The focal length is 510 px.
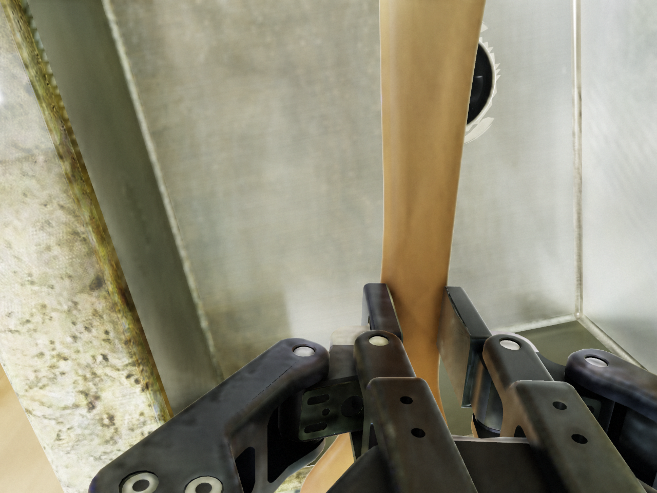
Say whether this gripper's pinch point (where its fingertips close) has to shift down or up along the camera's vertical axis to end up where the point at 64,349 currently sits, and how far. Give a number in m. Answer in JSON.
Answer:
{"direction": "down", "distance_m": 0.047}

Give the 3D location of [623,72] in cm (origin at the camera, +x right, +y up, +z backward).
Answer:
(22.5, 13.3, -38.4)

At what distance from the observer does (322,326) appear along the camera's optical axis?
521 mm

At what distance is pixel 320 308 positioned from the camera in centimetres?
51.5

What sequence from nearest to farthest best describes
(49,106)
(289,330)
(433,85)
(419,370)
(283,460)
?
(283,460), (433,85), (419,370), (49,106), (289,330)

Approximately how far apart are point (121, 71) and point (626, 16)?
39.1cm

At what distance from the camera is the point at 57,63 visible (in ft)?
1.002

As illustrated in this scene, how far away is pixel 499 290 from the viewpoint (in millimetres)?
520

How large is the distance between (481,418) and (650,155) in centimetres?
33.5

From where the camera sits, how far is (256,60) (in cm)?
43.0

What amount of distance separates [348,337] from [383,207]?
0.149 ft

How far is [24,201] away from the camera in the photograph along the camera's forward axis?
303 millimetres

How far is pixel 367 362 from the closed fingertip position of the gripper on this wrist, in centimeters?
6.0

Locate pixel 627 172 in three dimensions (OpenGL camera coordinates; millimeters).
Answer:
(240, 59, -405)

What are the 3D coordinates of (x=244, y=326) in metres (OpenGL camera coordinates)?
(-0.086, -0.082, -0.515)

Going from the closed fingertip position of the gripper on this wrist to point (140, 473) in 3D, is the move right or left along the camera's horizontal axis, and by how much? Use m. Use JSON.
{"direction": "left", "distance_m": 0.057}

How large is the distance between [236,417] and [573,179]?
472 mm

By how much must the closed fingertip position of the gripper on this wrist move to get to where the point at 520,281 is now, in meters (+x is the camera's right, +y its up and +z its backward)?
(0.169, -0.014, -0.348)

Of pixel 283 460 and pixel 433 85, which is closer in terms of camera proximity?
pixel 283 460

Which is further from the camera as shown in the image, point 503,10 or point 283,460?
point 503,10

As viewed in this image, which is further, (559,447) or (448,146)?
(448,146)

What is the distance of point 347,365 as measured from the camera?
0.122 metres

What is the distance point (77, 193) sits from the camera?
307 mm

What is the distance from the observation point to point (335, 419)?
0.118 meters

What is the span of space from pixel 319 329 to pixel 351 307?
41mm

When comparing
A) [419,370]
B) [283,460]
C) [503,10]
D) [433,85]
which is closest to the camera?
[283,460]

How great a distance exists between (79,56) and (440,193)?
0.295 metres
